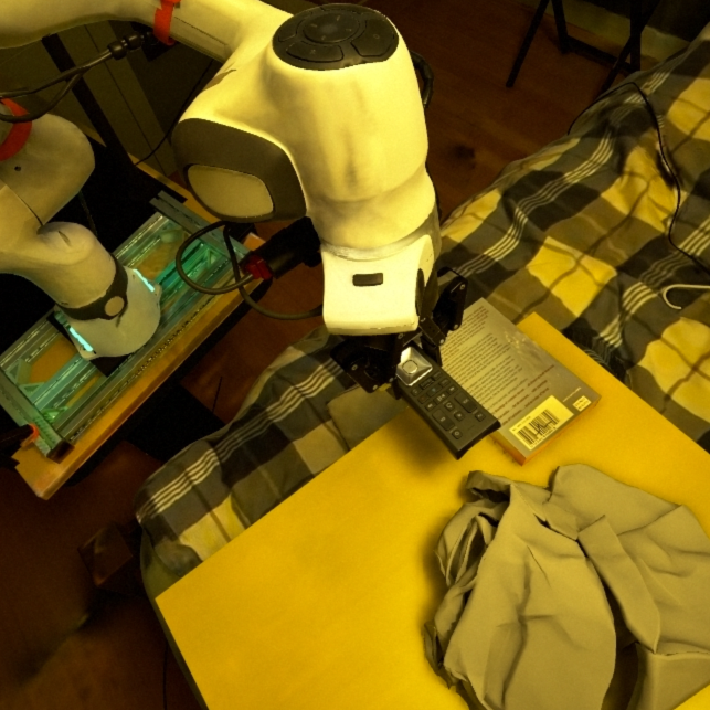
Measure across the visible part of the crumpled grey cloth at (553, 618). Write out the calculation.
Actual size ≈ 27.3 cm
Edges: (462, 697), (686, 504)
Size in the image = √((686 − 462)² + (697 − 504)²) = 296 px
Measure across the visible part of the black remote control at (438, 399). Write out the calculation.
Actual size ≈ 5.0 cm
Edges: (420, 418), (456, 382)
Size in the image = √((456 − 420)² + (418 − 382)²) = 51 px
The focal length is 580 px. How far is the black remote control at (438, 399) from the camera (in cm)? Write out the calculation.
Distance from the camera = focal length × actual size ÷ size in the image = 580 × 5.0 ÷ 51 = 56.9 cm
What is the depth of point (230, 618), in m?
0.603
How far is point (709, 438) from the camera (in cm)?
97.7
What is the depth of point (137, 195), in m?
1.239
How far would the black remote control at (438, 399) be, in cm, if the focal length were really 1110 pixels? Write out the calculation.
Distance from the camera = focal length × actual size ÷ size in the image = 1110 × 5.0 ÷ 51 = 108.8 cm
